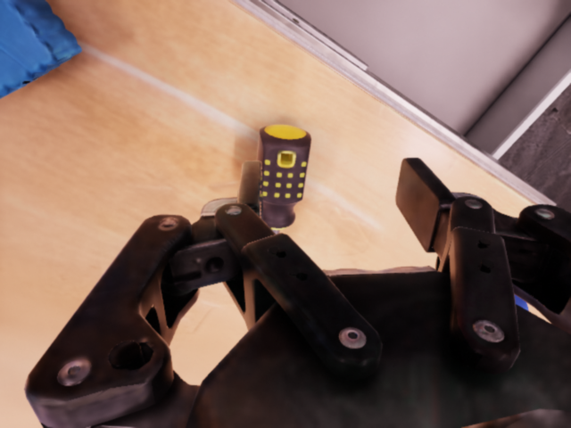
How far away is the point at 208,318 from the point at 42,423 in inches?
9.50

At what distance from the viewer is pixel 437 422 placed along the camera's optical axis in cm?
6.4

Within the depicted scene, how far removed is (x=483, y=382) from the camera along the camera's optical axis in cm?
7.0

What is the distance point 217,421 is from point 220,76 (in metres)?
0.18

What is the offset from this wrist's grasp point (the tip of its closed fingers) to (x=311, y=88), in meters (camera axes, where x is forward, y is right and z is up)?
(0.051, -0.004, 0.055)

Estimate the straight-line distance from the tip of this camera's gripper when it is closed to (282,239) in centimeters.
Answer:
7.6

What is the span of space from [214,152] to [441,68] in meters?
0.31

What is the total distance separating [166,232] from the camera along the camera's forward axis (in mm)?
105

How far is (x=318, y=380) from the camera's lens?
0.230ft

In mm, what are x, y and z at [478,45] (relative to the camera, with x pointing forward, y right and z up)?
(416, 207, 181)

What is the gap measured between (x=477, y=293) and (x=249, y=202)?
70 millimetres

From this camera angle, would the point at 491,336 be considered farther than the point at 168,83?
No

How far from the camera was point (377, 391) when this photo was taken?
0.224 ft

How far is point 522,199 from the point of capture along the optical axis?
27.1 centimetres

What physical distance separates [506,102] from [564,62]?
6.2 cm

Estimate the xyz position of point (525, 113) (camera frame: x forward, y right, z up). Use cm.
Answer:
(40.5, 25.1, 10.5)

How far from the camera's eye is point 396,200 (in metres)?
0.17

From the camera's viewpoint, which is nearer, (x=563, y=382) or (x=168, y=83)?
(x=563, y=382)

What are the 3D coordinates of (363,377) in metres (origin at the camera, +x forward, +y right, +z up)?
(0.069, 0.014, -0.029)

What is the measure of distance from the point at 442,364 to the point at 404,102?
0.25m

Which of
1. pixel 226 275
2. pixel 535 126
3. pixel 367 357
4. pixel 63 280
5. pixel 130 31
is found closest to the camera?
pixel 367 357

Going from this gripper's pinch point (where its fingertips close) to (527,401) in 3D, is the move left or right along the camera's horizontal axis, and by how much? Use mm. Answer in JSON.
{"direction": "right", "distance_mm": 23}

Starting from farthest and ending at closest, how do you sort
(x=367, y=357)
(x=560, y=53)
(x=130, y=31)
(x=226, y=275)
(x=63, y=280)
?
1. (x=560, y=53)
2. (x=63, y=280)
3. (x=130, y=31)
4. (x=226, y=275)
5. (x=367, y=357)

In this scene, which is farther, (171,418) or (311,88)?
(311,88)

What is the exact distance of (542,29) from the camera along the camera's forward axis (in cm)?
41.3

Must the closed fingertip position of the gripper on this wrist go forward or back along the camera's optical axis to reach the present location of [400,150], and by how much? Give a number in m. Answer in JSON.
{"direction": "forward", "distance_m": 0.076}

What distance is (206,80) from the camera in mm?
210
